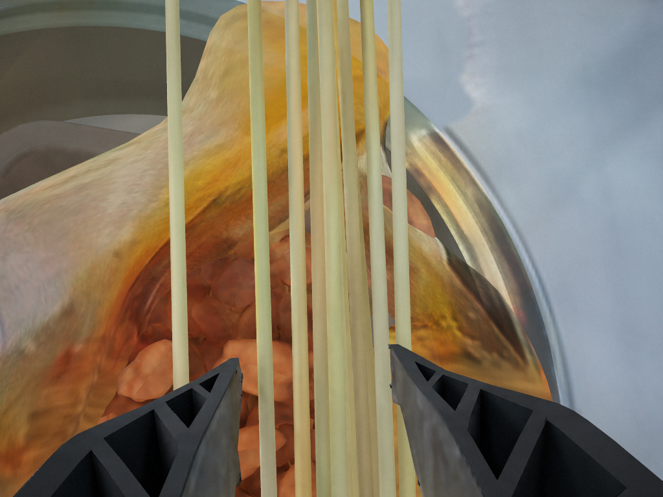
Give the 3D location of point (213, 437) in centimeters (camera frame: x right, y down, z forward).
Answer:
(-1.5, 2.4, 8.7)

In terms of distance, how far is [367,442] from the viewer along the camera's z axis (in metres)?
0.127

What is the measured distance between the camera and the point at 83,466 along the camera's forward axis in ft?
0.255

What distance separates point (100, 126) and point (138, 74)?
0.043 m

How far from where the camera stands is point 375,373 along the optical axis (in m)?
0.127

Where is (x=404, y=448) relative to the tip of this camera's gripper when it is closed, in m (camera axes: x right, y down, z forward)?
(0.016, 0.010, 0.001)

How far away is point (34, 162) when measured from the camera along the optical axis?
0.306 metres

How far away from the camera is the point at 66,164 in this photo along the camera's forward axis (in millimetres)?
312

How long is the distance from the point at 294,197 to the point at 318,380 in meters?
0.034

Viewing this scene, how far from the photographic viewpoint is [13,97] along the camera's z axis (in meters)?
0.357

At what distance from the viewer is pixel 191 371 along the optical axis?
301 mm

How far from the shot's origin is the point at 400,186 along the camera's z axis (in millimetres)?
138

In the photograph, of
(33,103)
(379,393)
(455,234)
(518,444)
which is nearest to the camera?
(518,444)

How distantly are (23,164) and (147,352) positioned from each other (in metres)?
0.101

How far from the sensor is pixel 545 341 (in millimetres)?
273

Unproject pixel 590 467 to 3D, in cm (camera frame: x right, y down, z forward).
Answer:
(2.8, 2.3, 7.3)

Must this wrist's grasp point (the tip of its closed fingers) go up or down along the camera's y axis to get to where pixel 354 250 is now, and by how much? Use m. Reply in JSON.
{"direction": "up", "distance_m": 0.026}

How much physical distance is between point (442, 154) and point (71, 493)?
0.239 m

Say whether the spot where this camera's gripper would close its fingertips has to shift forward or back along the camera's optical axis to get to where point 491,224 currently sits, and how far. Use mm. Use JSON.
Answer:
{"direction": "forward", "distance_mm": 161}

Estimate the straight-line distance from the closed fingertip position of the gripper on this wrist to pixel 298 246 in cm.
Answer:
2.7

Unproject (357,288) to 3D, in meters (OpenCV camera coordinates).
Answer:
(0.005, 0.008, 0.134)

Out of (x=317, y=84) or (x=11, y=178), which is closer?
(x=317, y=84)

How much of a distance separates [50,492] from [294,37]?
96mm

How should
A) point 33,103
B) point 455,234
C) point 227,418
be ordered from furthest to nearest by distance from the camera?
point 33,103 > point 455,234 > point 227,418

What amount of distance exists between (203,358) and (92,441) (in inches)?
8.93

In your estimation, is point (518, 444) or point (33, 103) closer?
point (518, 444)

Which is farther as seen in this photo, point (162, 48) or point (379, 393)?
point (162, 48)
